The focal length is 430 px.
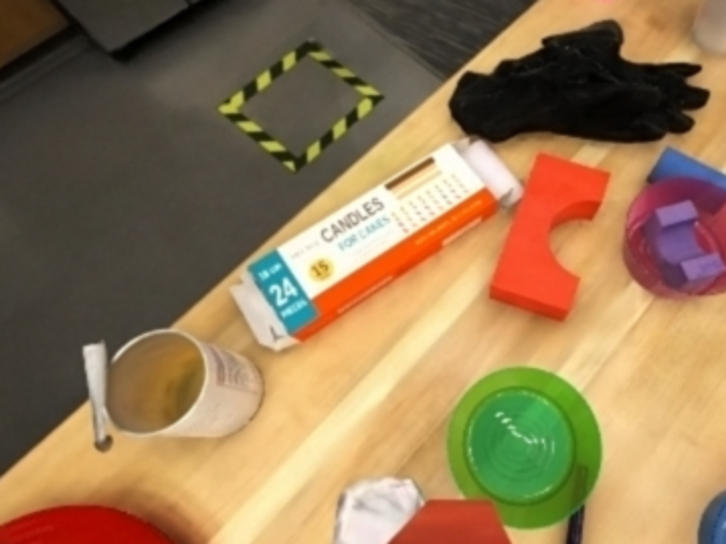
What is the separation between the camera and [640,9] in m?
0.489

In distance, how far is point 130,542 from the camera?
38.0 cm

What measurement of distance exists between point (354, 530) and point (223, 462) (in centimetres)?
17.9

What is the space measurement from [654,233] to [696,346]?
11.4 centimetres

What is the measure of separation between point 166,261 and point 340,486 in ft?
5.102

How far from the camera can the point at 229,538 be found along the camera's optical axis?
0.377 meters

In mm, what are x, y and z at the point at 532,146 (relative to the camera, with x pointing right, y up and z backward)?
(191, 137, -450)

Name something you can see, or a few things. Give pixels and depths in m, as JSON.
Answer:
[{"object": "black glove", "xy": [625, 108], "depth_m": 0.385}]

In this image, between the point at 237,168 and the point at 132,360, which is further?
the point at 237,168

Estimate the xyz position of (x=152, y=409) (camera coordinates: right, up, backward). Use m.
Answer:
(-0.159, -0.115, -0.396)

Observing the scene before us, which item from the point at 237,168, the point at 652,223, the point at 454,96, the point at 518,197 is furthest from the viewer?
the point at 237,168

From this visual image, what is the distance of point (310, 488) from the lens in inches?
14.76

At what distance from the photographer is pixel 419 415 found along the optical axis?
0.373m

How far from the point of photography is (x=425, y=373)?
1.267ft

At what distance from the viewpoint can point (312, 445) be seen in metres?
0.388

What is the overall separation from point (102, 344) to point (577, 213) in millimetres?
410

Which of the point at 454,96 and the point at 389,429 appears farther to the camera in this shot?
the point at 454,96

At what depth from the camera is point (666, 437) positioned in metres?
0.308
